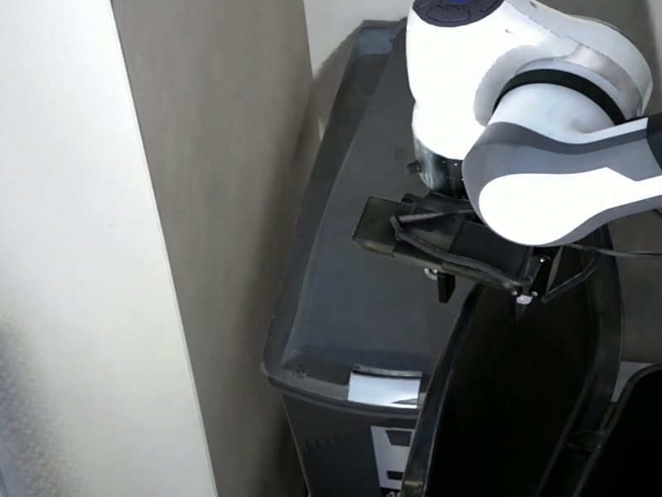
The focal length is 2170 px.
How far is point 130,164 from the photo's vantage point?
5.885 ft

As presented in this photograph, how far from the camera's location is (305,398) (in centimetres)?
212.7

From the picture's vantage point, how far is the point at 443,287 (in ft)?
5.96

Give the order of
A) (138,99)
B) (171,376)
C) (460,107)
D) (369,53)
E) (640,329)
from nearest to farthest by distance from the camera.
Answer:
(460,107) → (138,99) → (171,376) → (369,53) → (640,329)

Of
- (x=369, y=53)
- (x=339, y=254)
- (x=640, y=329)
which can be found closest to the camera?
(x=339, y=254)

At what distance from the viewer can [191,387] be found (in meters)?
2.02

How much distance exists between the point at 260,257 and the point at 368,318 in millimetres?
178

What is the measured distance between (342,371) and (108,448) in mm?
242

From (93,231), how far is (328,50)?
619mm

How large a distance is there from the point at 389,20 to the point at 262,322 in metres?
0.36

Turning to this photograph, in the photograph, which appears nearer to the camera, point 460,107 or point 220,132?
point 460,107

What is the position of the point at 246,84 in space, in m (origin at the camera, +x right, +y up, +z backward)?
(-0.082, 0.161, -2.127)

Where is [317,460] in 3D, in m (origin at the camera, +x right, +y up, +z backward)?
(-0.014, -0.219, -2.242)

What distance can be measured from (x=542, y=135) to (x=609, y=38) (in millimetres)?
112

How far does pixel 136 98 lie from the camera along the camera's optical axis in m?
1.75

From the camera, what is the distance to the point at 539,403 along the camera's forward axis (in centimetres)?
204.2

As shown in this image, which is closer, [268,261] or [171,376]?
[171,376]

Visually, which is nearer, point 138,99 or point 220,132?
point 138,99

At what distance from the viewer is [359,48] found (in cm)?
233.9

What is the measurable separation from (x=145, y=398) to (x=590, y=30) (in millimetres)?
671

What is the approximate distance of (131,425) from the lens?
6.841ft

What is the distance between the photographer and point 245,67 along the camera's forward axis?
6.937 ft

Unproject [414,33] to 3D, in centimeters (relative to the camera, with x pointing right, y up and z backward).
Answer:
(6.0, 15.5, -157.1)
